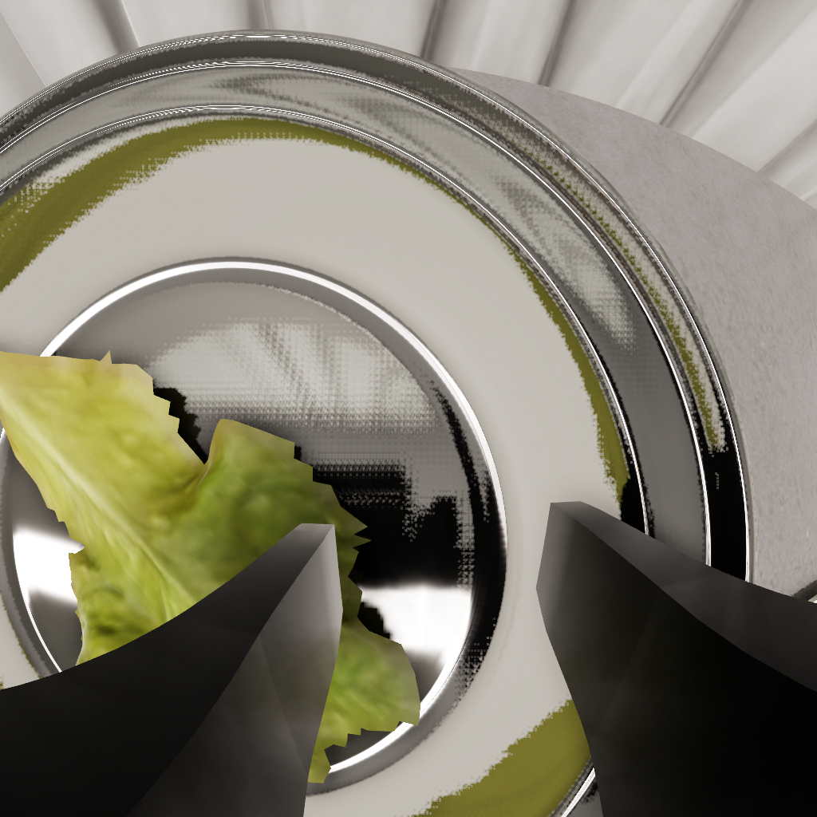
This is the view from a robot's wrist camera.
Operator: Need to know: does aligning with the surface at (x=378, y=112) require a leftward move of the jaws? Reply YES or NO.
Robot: YES
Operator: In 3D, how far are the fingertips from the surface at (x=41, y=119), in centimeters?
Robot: 15.2
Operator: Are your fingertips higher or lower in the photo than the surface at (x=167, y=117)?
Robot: lower
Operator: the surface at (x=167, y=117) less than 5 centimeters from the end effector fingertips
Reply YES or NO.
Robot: NO
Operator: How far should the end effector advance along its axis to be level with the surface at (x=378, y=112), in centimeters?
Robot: 2.4
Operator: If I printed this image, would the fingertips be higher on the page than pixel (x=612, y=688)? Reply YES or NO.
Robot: YES
